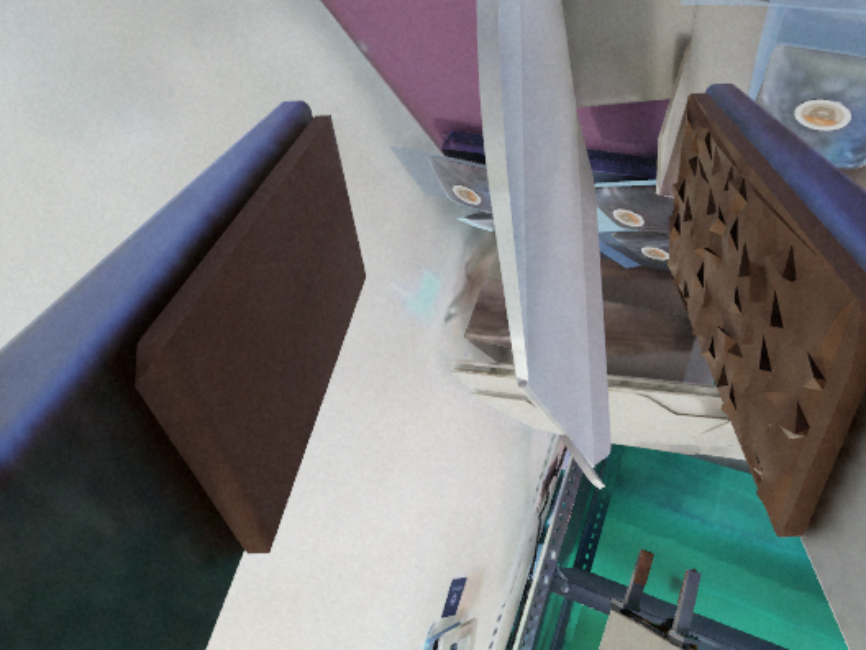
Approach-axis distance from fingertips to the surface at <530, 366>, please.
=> roughly 4.2 cm
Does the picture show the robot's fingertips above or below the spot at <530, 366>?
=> above
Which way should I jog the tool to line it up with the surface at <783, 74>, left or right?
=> right
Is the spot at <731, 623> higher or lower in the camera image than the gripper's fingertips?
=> lower
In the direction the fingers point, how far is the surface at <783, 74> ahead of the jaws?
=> roughly 32.5 cm
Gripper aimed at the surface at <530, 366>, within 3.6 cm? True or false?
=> false
